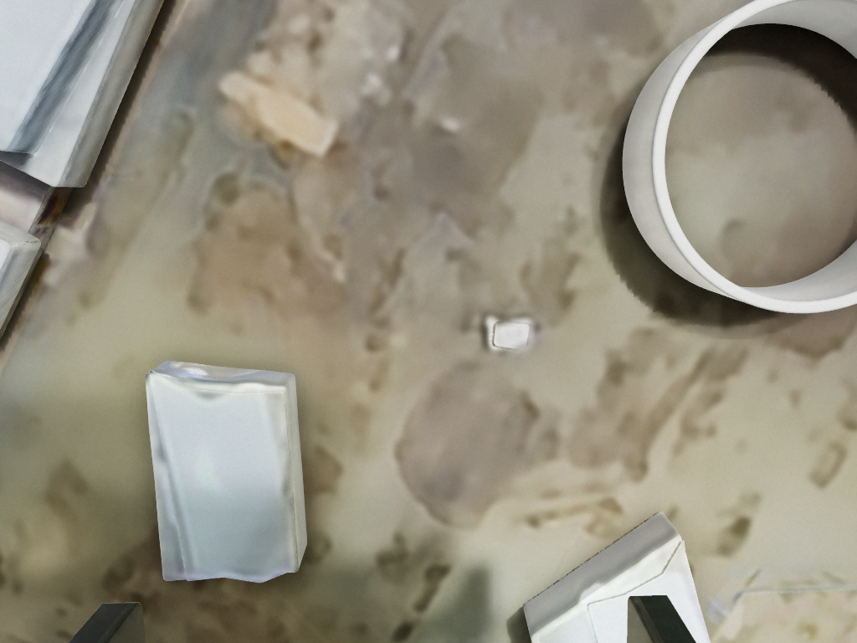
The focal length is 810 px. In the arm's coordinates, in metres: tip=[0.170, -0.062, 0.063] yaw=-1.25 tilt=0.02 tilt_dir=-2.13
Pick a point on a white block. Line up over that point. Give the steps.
White block: pixel (551, 623)
Where the gripper would land: (402, 459)
Gap right in the image ≈ 0.043 m
Gap up in the image ≈ -0.044 m
Image right, in the arm's axes = (cos(yaw), sin(yaw)) = (cos(-1.25), sin(-1.25)) = (0.315, -0.949)
Image up, in the arm's axes = (-sin(yaw), cos(yaw)) = (0.949, 0.315)
Move = gap right × image right + gap up × image up = 0.043 × (0.315, -0.949) + (-0.044) × (0.949, 0.315) = (-0.028, -0.055) m
New position = tip + move = (0.170, -0.062) + (-0.028, -0.055) = (0.142, -0.117) m
Length of the move = √((-0.028)² + (-0.055)²) = 0.062 m
Lined up already (within 0.02 m)? 0.062 ≥ 0.02, so no
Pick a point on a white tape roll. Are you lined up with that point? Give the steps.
White tape roll: pixel (640, 146)
Where the gripper would land: (402, 459)
Gap right in the image ≈ 0.066 m
Gap up in the image ≈ 0.092 m
Image right, in the arm's axes = (cos(yaw), sin(yaw)) = (cos(-1.25), sin(-1.25)) = (0.315, -0.949)
Image up, in the arm's axes = (-sin(yaw), cos(yaw)) = (0.949, 0.315)
Move = gap right × image right + gap up × image up = 0.066 × (0.315, -0.949) + 0.092 × (0.949, 0.315) = (0.108, -0.034) m
New position = tip + move = (0.170, -0.062) + (0.108, -0.034) = (0.278, -0.096) m
Length of the move = √(0.108² + (-0.034)²) = 0.113 m
Lined up (within 0.02 m)? 0.113 ≥ 0.02, so no
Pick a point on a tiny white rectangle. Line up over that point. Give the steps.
Tiny white rectangle: pixel (514, 331)
Where the gripper would land: (402, 459)
Gap right in the image ≈ 0.034 m
Gap up in the image ≈ 0.040 m
Image right, in the arm's axes = (cos(yaw), sin(yaw)) = (cos(-1.25), sin(-1.25)) = (0.315, -0.949)
Image up, in the arm's axes = (-sin(yaw), cos(yaw)) = (0.949, 0.315)
Move = gap right × image right + gap up × image up = 0.034 × (0.315, -0.949) + 0.040 × (0.949, 0.315) = (0.049, -0.020) m
New position = tip + move = (0.170, -0.062) + (0.049, -0.020) = (0.219, -0.082) m
Length of the move = √(0.049² + (-0.020)²) = 0.053 m
Lined up already (within 0.02 m)? 0.053 ≥ 0.02, so no
